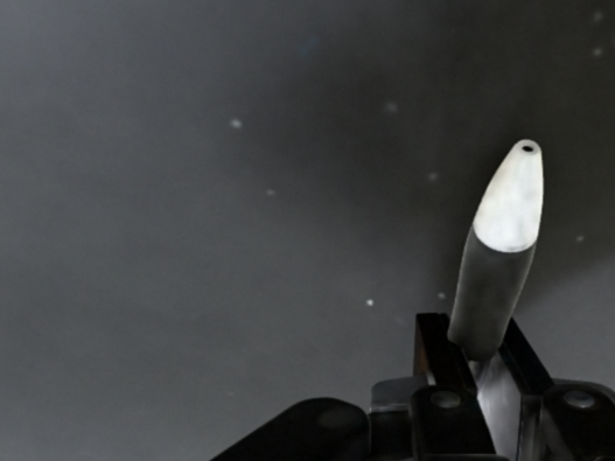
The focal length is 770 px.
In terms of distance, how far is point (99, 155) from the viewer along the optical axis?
152 millimetres

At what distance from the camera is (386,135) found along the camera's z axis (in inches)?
5.82

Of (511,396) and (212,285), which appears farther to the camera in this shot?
(212,285)

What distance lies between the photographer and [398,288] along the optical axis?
182 millimetres

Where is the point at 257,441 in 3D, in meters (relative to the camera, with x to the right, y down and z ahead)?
(-0.007, 0.031, 0.113)

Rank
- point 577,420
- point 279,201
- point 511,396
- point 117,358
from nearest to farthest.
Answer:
point 577,420 < point 511,396 < point 279,201 < point 117,358

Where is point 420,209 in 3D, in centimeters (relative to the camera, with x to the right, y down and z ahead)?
(2.4, -0.4, 16.3)

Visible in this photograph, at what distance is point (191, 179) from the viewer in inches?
6.15

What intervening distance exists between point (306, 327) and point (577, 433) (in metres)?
0.088

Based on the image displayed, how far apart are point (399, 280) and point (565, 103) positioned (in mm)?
58

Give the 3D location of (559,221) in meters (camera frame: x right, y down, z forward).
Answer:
(0.054, -0.002, 0.165)

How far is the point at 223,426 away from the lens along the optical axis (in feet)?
0.754

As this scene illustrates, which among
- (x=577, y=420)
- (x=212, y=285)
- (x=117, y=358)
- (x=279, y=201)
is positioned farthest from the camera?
(x=117, y=358)

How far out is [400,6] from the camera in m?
0.128

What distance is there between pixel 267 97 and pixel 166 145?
0.023m

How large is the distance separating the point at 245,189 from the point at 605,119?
0.071 metres

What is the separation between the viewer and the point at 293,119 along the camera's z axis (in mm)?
145

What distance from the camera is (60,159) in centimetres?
15.2

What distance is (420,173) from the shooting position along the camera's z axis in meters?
0.155

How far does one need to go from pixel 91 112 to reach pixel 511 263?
81 millimetres

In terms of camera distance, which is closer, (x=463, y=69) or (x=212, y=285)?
(x=463, y=69)

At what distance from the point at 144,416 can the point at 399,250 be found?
0.100 m

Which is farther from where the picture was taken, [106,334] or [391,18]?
[106,334]
